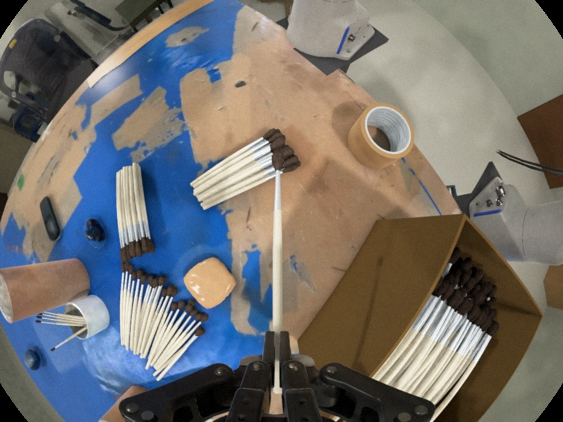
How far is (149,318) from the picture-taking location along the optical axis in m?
0.346

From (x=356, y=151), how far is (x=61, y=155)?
0.693 m

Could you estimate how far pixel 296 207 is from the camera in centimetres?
37.8

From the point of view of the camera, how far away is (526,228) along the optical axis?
0.749 feet

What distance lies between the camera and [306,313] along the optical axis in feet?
1.202

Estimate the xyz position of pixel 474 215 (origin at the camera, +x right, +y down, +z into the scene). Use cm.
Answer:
(41.7, 1.0, 36.8)

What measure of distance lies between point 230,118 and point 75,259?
0.470m

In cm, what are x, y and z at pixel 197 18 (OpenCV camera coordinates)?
(-21.1, -48.4, 40.1)

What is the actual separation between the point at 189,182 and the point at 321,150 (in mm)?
240

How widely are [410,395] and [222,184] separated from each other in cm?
33.4

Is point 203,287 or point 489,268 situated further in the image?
point 203,287

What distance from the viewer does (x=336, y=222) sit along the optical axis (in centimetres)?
37.7

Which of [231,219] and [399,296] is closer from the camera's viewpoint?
[399,296]

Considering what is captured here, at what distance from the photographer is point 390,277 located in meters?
0.233

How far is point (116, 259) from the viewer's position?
368 millimetres

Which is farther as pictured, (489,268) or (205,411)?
(489,268)

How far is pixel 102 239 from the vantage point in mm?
347

